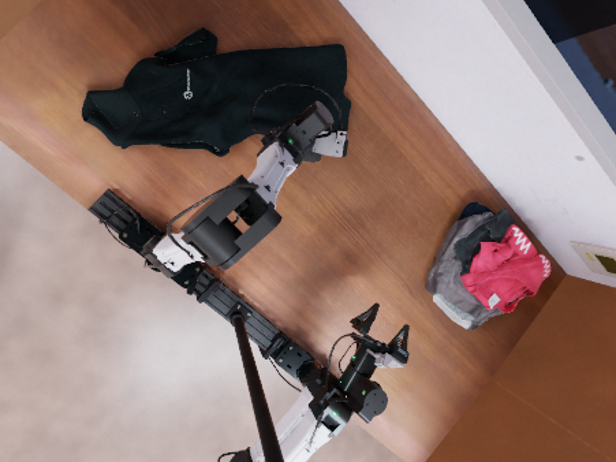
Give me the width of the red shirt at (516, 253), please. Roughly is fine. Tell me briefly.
Somewhere near 9 in.
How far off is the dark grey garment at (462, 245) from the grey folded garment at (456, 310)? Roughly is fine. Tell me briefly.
Looks like 8 in.
